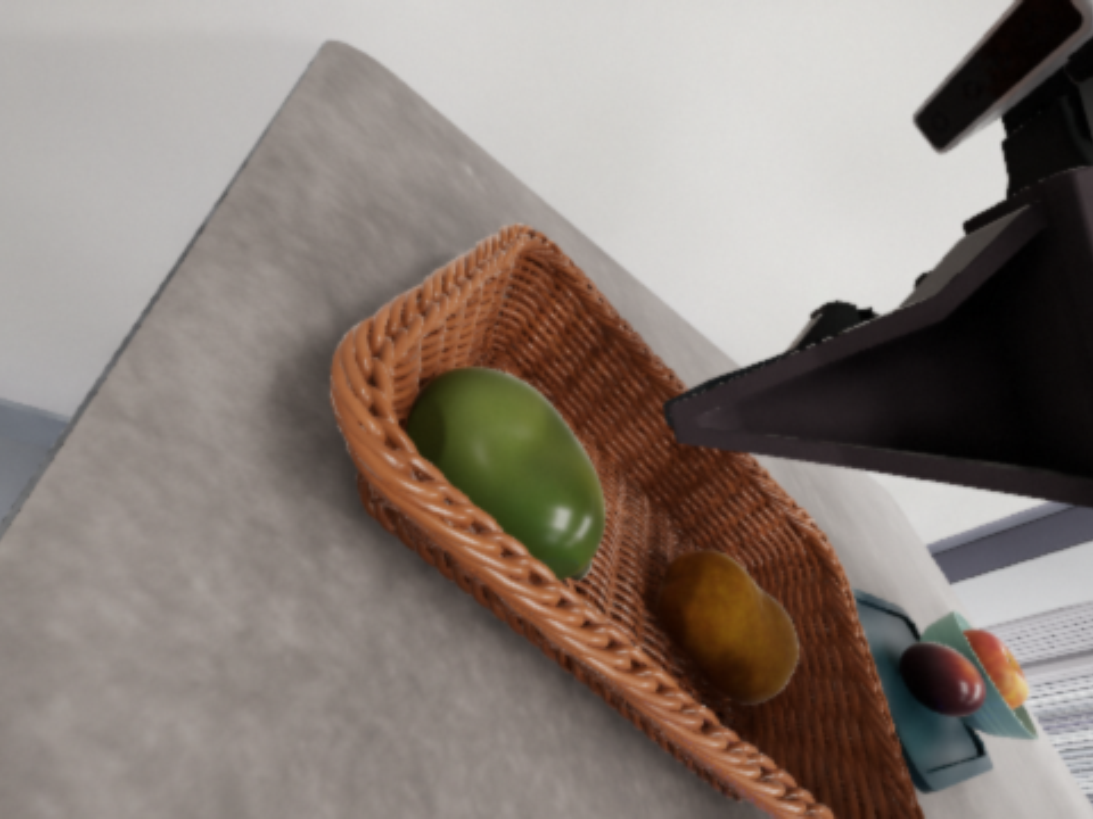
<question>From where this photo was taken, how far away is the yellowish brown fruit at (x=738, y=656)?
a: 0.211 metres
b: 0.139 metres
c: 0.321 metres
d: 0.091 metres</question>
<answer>a</answer>
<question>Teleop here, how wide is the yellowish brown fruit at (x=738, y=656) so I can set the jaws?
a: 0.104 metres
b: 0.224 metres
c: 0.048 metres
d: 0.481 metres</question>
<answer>c</answer>
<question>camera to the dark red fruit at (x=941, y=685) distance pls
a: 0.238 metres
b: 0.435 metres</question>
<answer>b</answer>
